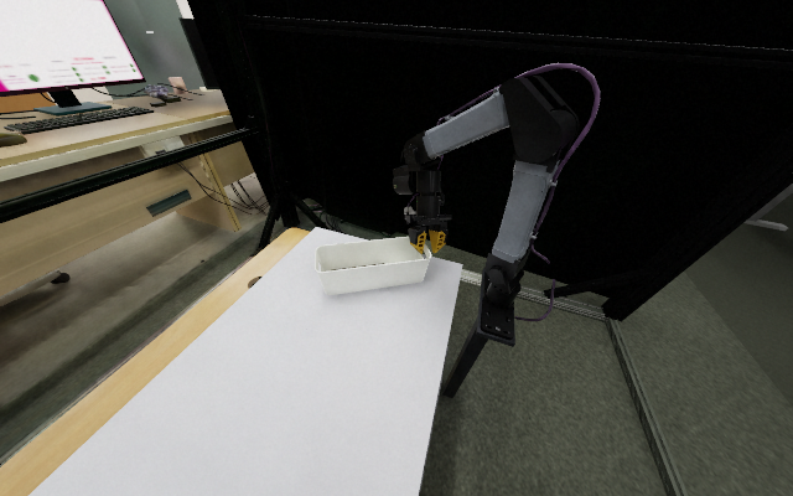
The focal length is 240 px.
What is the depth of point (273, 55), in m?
1.220
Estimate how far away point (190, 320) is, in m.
0.547
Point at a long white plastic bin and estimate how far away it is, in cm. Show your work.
Location: (395, 249)
Endpoints: (370, 240), (375, 288)
Apparent size = sqrt((375 - 370)^2 + (288 - 240)^2) = 48 px
Real size ≈ 12.5 cm
Distance = focal length * real size / apparent size = 240 * 12.5 / 48 = 62.5 cm
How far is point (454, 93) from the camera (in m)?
1.056
